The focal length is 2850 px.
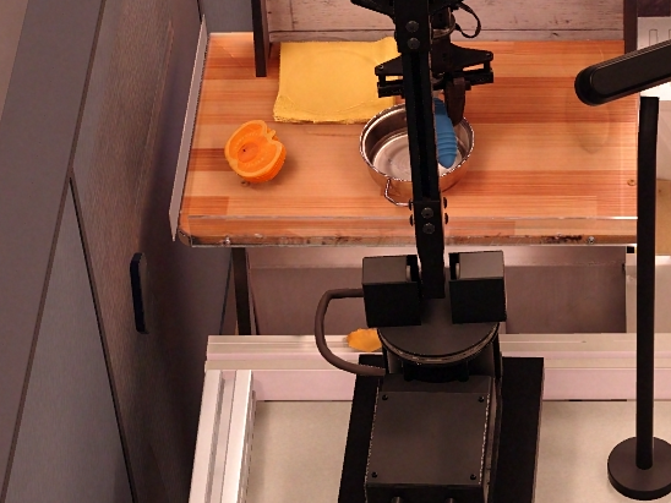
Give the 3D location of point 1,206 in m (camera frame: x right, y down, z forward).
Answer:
(-0.254, -0.034, 2.166)

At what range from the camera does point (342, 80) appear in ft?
8.411

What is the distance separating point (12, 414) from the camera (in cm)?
201.7

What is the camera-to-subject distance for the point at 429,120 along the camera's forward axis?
209.1cm

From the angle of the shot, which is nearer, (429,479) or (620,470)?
(429,479)

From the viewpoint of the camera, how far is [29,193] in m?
2.173

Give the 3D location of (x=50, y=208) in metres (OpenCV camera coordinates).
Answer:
(-0.216, -0.032, 2.160)

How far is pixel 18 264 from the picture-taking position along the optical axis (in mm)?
2121

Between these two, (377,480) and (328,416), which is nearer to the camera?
(377,480)

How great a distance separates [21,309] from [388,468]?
0.299 metres

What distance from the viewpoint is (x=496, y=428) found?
2.206m

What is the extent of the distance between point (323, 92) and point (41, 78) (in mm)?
366

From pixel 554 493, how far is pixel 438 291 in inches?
8.61

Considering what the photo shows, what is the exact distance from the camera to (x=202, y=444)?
2.292 m

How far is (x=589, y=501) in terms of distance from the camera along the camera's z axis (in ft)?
7.456

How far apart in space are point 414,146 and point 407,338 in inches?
6.52

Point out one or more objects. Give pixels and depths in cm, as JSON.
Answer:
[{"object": "orange pumpkin", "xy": [244, 154], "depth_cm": 247.7}]

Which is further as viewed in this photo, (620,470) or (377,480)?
(620,470)
